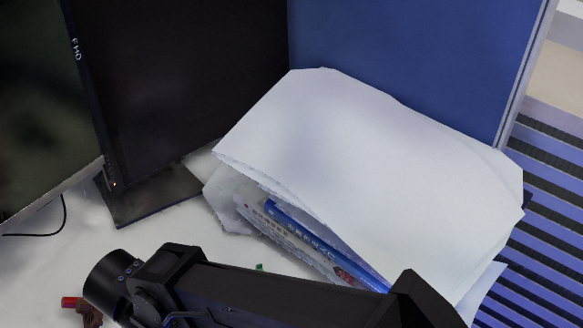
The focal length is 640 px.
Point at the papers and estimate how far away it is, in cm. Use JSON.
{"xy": [363, 142], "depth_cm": 90.7}
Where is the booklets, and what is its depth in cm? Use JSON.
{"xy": [334, 278], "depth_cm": 87.4}
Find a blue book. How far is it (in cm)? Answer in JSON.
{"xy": [360, 275], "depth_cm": 82.8}
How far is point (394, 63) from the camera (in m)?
0.934
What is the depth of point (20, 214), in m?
0.778
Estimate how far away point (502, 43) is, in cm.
81.0
